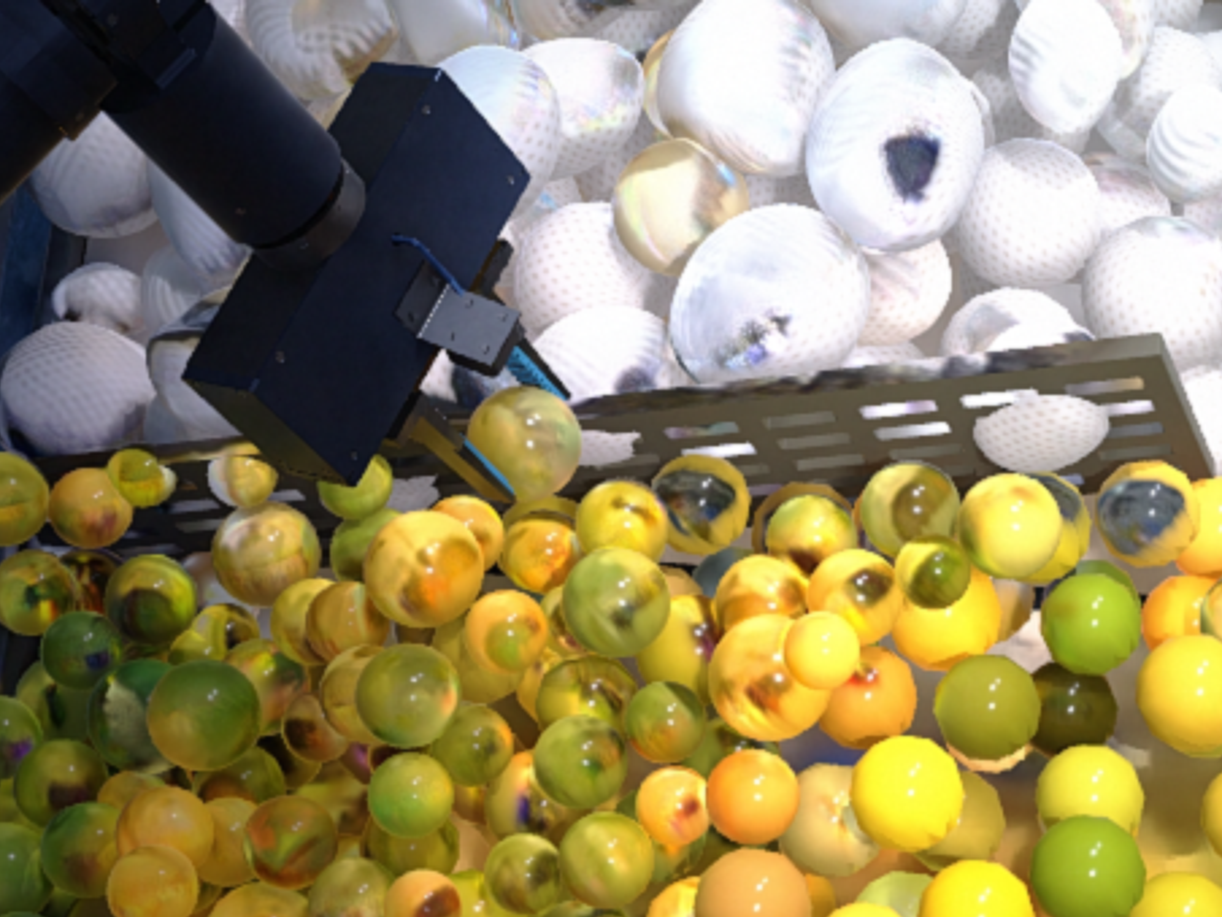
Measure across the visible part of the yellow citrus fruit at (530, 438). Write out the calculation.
True span ~ 5.1 cm
Edges: (494, 394), (567, 482)
Span in pixels = sqrt((567 - 494)**2 + (482 - 394)**2) = 114 px
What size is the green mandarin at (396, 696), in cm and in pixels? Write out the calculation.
True span ~ 5.2 cm
Edges: (354, 696), (462, 696)
Span in pixels = 462 - 354 = 108 px
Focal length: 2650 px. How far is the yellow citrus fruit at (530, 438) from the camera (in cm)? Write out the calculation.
Depth = focal length * true span / span in pixels = 2650 * 5.1 / 114 = 118.6 cm
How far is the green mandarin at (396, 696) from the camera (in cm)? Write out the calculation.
Depth = focal length * true span / span in pixels = 2650 * 5.2 / 108 = 127.6 cm
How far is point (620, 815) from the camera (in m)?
1.298
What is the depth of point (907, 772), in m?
1.245
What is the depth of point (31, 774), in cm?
139.7
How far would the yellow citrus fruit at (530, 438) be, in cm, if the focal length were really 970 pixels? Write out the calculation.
Depth = focal length * true span / span in pixels = 970 * 5.1 / 114 = 43.4 cm
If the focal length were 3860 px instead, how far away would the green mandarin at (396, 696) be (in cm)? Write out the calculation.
Depth = focal length * true span / span in pixels = 3860 * 5.2 / 108 = 185.9 cm
